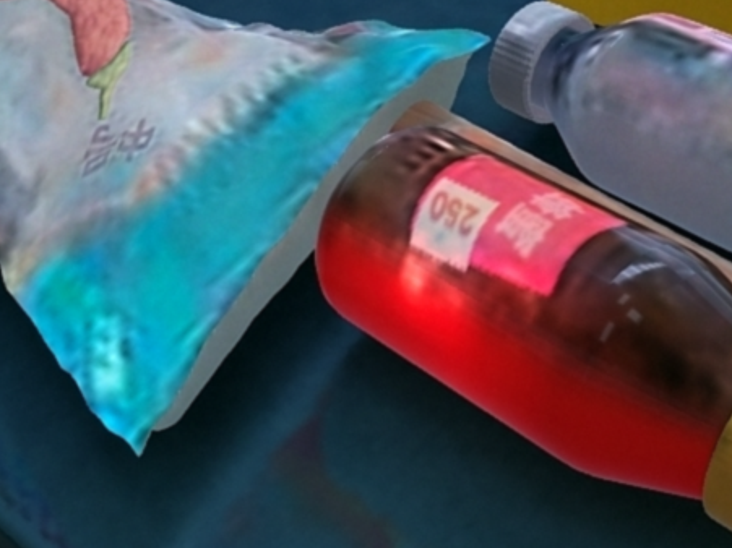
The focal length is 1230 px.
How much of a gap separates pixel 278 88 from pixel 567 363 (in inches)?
5.26

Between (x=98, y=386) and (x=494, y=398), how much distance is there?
0.10 meters

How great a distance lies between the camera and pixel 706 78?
12.48 inches

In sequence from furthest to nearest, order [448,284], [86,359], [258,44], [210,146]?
[258,44], [210,146], [86,359], [448,284]

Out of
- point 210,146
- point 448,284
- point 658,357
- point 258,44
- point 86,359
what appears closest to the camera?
point 658,357

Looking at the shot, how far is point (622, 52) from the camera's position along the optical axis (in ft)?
1.09

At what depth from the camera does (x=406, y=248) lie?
0.964 ft

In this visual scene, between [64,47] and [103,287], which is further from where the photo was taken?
[64,47]

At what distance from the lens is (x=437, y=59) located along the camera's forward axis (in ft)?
1.19

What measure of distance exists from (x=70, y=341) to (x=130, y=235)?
0.106 ft

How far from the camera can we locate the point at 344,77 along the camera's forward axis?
35.9cm

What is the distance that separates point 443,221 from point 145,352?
0.08 m

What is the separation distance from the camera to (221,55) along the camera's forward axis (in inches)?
14.42

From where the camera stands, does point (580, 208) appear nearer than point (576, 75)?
Yes

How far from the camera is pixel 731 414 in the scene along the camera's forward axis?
0.25m

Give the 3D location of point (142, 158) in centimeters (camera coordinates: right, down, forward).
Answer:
(-6.2, -3.2, 34.2)

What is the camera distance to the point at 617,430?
0.861 ft

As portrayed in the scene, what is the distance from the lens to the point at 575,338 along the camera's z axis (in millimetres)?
264

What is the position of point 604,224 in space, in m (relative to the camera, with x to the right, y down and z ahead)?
(0.054, -0.011, 0.281)

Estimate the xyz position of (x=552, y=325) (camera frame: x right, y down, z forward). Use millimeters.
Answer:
(40, 11, 268)

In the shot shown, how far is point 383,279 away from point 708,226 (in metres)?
0.09

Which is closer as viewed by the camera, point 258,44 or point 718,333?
point 718,333

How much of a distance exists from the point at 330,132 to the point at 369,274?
0.194 feet
